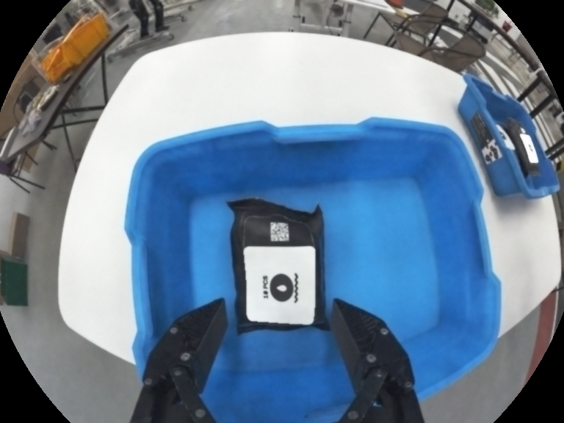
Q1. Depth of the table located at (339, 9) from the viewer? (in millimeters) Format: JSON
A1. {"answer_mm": 830}

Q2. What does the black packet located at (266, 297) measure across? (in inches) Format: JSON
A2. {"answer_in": 3.0}

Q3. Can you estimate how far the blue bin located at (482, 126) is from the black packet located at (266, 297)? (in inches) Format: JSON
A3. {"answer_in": 16.2}

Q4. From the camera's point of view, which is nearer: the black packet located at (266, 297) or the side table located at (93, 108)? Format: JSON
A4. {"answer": "black packet"}

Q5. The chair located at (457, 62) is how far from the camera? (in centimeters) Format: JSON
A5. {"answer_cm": 75.5}

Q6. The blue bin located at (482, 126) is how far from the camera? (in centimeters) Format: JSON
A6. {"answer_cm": 20.8}

